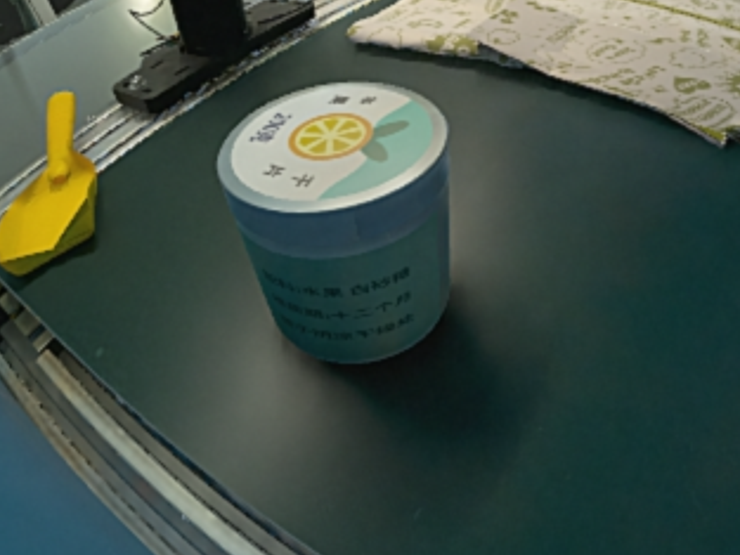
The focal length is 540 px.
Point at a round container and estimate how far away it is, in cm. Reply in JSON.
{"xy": [381, 277], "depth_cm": 18.4}
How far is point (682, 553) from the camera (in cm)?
15.8
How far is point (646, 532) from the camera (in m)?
0.166
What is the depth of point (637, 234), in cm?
26.2
